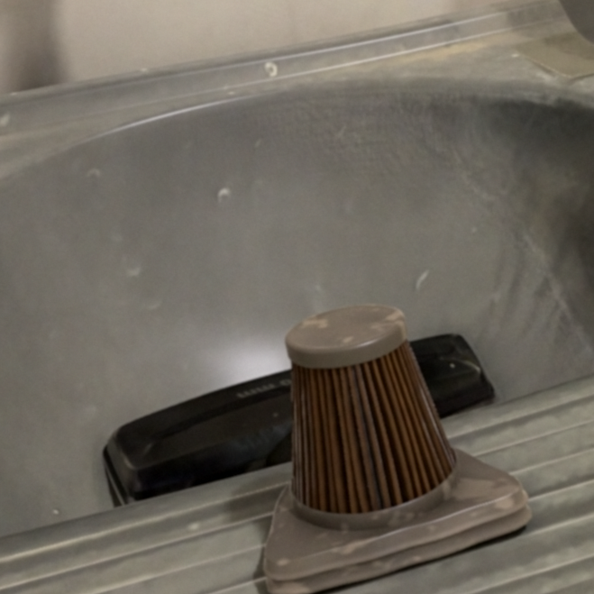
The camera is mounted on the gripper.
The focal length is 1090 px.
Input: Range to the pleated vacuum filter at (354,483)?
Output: 42.1 centimeters, roughly.
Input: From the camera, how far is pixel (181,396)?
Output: That's 72.5 centimeters.
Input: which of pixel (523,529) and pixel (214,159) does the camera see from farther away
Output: Probably pixel (214,159).
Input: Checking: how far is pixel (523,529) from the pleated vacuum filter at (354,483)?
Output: Somewhere around 7.3 centimeters.
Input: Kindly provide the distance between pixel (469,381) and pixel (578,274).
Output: Just about 10.1 centimeters.
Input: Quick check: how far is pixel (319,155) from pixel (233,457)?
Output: My estimate is 23.1 centimeters.
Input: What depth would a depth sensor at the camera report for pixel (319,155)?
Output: Maybe 75.6 centimeters.
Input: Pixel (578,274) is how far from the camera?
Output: It's roughly 69.2 centimeters from the lens.
